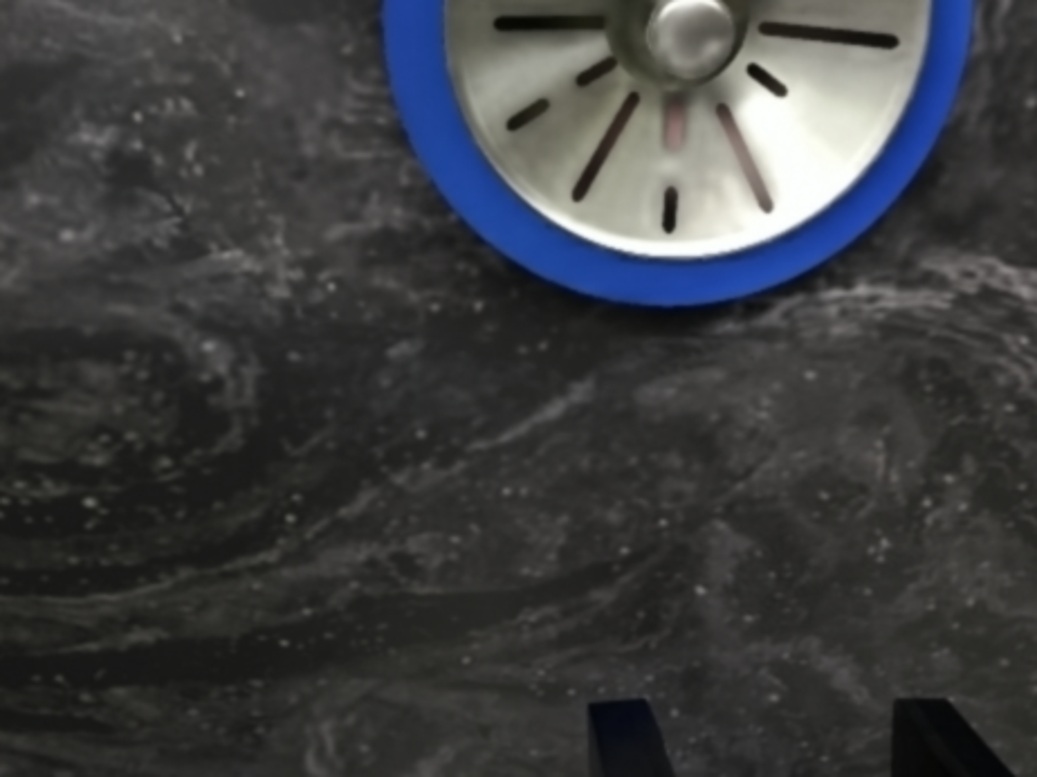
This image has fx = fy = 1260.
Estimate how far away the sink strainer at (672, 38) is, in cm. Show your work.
Actual span ~ 8.5 cm
Opposite edges: (442, 38), (929, 38)
Span in pixels = 929 - 442 = 487 px
Depth = focal length * actual span / span in pixels = 1260 * 8.5 / 487 = 22.0 cm
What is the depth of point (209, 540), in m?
0.290
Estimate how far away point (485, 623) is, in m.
0.295
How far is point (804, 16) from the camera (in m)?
0.229
